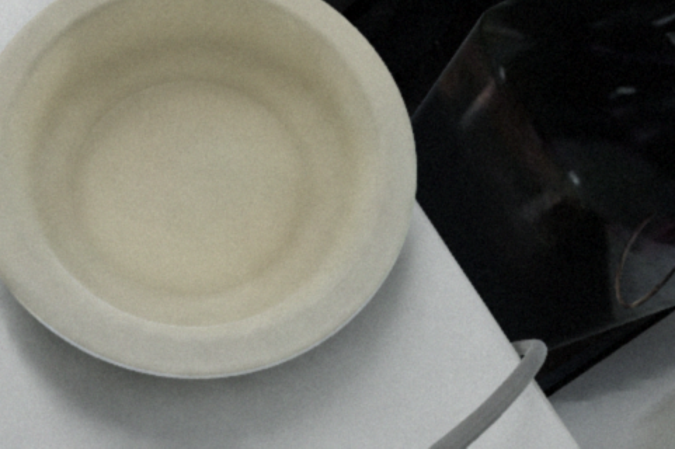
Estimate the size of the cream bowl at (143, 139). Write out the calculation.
Actual span: about 15.6 cm
Opposite edges: (36, 14), (346, 324)
Span in the image = sqrt((346 - 36)^2 + (324 - 14)^2) = 438 px
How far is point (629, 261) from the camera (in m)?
0.688
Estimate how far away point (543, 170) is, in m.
0.721
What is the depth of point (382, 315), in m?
0.332
